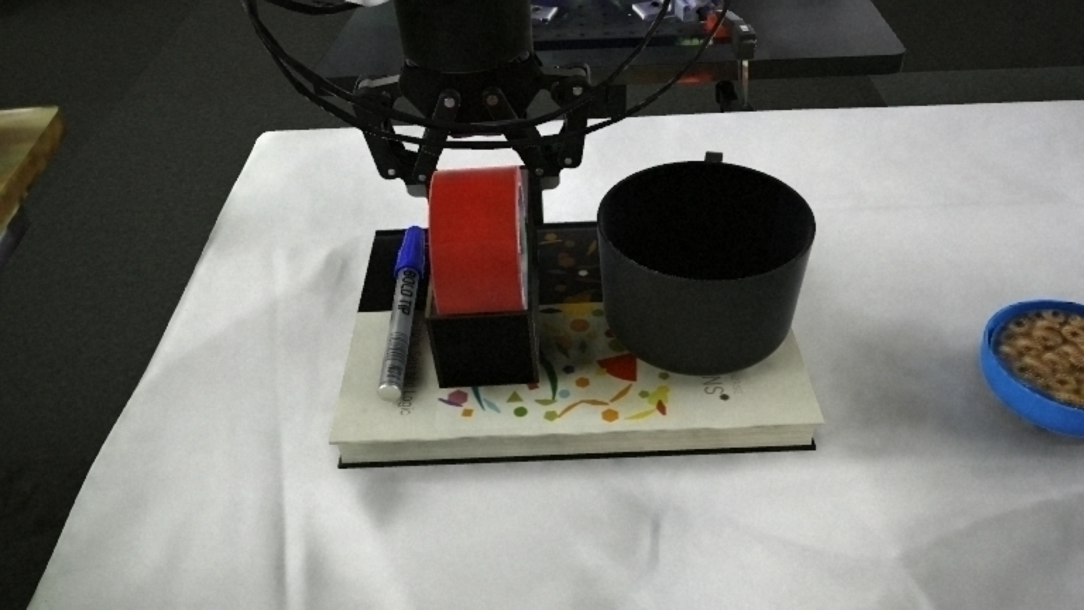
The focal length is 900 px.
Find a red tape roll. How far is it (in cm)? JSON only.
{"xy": [496, 233], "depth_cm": 48.6}
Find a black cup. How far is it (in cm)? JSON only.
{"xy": [700, 232], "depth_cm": 60.0}
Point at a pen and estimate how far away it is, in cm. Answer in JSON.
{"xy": [393, 363], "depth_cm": 53.9}
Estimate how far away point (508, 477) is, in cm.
52.1
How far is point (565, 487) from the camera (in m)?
0.51
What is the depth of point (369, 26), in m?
1.00
